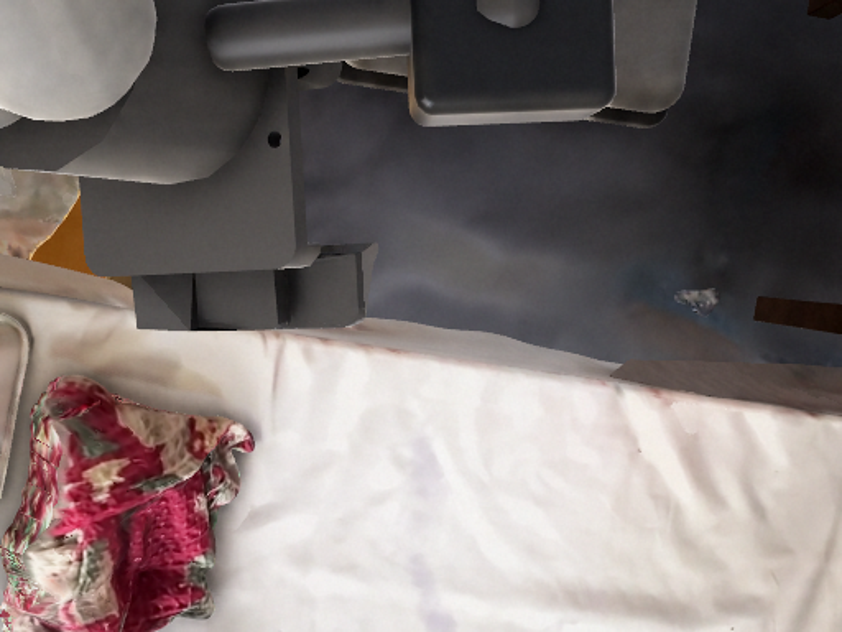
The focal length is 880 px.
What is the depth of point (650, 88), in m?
1.163
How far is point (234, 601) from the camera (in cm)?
56.7
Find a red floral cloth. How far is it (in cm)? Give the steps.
Location: (124, 511)
Endpoints: (21, 498), (215, 545)
Span in the image = sqrt((215 - 21)**2 + (545 - 498)**2) = 200 px
Real span ~ 12.0 cm
Depth = focal length * real span / span in the image = 880 * 12.0 / 200 = 52.8 cm
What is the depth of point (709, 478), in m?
0.589
